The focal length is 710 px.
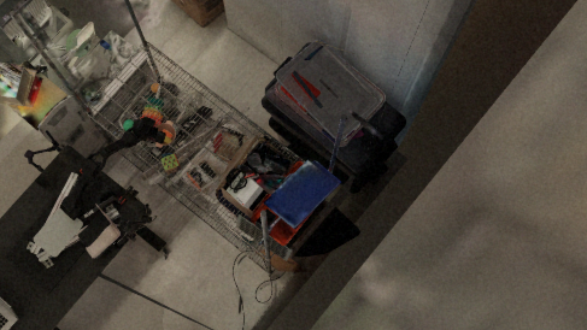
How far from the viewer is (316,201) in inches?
129.91

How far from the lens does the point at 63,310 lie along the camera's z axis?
11.742 feet

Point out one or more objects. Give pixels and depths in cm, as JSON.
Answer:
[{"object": "blue rectangular slab", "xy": [306, 184], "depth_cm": 331.2}, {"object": "white carton", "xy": [251, 195], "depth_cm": 349.2}]

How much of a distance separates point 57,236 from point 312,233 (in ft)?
4.62

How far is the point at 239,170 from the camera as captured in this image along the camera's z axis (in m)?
3.57

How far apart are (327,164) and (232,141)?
0.67 m

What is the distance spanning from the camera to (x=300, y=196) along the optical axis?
3292mm

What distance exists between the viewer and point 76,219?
3.65 m

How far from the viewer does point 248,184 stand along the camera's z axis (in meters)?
3.52

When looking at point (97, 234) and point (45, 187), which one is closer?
point (97, 234)

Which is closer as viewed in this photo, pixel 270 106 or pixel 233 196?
pixel 233 196

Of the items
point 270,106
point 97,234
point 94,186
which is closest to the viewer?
point 97,234

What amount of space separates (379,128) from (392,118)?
0.299ft

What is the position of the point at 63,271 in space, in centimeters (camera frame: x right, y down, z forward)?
(-117.6, 54.5, 361.9)

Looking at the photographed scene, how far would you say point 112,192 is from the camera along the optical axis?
3.73 m

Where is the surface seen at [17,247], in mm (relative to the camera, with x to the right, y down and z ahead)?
(-1422, 425, 3649)

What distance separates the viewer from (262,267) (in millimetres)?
4291

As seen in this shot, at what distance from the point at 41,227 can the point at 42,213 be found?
0.07 meters
